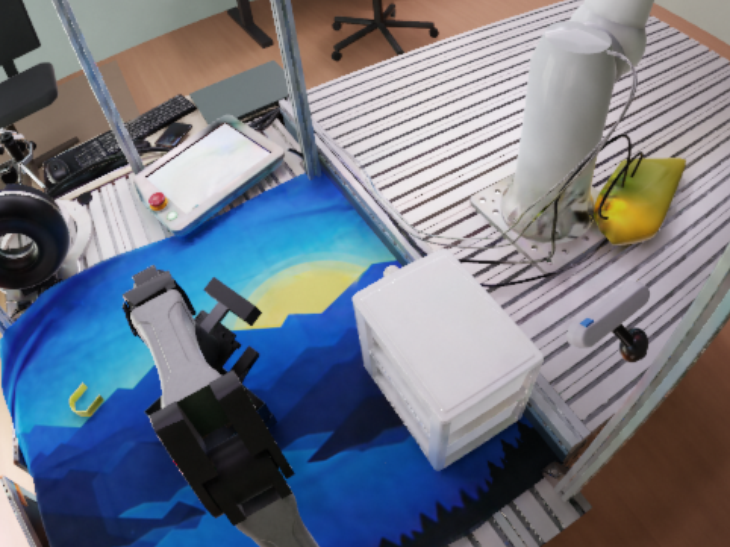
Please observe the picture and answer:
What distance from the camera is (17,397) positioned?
3.183ft

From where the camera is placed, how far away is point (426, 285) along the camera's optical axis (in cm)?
82.2

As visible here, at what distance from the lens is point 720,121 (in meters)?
1.197

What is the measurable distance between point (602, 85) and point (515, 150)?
41.8cm

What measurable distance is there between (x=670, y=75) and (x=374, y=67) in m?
0.811

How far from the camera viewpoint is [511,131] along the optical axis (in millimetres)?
1219

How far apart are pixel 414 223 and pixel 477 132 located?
308mm

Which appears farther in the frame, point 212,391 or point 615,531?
point 615,531

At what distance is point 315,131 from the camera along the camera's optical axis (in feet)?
4.213

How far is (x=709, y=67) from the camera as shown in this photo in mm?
1347

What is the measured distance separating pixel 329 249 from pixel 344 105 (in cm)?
39.7

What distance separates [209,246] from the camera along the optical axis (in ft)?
3.864

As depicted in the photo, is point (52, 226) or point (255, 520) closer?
point (255, 520)

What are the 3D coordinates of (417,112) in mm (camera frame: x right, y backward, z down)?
(123, -1284, -371)

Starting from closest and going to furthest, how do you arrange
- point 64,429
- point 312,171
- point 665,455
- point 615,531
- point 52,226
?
point 64,429 → point 52,226 → point 312,171 → point 615,531 → point 665,455

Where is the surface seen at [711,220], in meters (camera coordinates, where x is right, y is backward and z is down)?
(0.704, -1.012, -0.095)

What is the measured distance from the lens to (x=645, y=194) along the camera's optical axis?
39.97 inches
